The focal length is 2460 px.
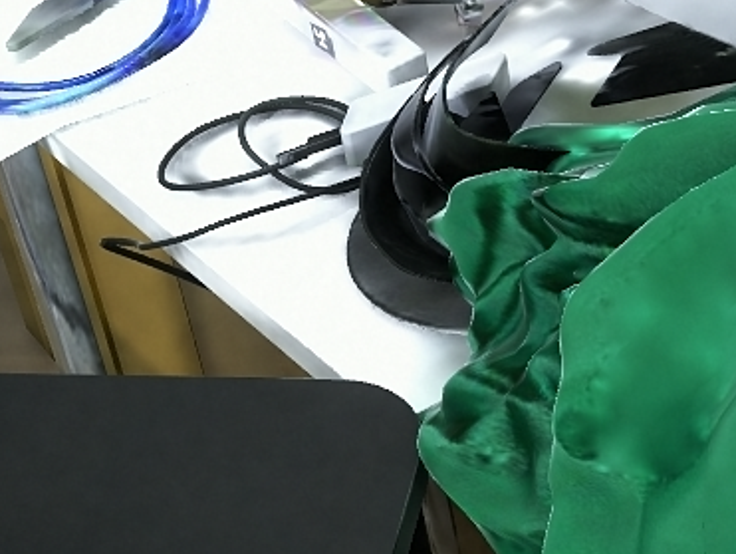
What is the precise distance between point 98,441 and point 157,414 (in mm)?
33

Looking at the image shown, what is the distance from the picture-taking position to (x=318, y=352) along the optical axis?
1.307 meters

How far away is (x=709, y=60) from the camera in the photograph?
1456 mm

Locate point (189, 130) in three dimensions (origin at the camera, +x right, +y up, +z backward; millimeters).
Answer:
(-108, 89, -1492)

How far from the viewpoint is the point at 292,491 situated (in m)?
1.190

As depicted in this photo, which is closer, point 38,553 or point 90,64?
point 38,553

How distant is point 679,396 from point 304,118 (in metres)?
0.474

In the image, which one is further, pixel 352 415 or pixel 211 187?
pixel 211 187

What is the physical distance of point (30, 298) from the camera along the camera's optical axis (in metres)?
2.491

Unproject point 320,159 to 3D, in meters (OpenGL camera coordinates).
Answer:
(-0.028, 0.069, -1.445)

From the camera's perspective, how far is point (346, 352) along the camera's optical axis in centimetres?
130.3

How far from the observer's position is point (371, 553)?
1148 mm

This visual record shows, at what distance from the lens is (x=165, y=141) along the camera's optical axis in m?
1.486

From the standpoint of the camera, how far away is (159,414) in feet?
4.105

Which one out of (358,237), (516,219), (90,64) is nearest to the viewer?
(516,219)

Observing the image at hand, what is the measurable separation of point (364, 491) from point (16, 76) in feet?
1.637

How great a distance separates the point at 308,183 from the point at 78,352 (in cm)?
57.5

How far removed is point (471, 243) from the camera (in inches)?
47.52

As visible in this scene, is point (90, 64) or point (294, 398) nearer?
point (294, 398)

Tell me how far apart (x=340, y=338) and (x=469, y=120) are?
176mm

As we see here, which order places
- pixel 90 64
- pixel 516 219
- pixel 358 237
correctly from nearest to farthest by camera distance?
pixel 516 219, pixel 358 237, pixel 90 64

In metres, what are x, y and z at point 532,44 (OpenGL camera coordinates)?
(0.100, 0.142, -1.503)

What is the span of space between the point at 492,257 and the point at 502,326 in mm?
35
